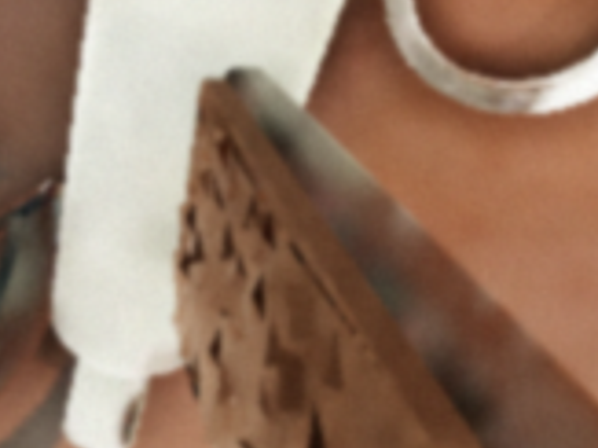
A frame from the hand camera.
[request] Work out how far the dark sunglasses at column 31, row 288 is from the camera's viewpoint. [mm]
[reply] 183 millimeters
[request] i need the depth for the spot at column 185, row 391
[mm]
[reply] 206 millimeters
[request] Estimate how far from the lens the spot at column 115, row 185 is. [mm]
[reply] 168 millimeters
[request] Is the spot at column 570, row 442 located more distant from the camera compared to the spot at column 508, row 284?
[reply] No
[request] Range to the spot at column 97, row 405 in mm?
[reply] 183 millimeters
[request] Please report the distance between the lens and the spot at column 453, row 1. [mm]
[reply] 176 millimeters
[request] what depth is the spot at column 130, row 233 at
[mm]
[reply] 169 millimeters
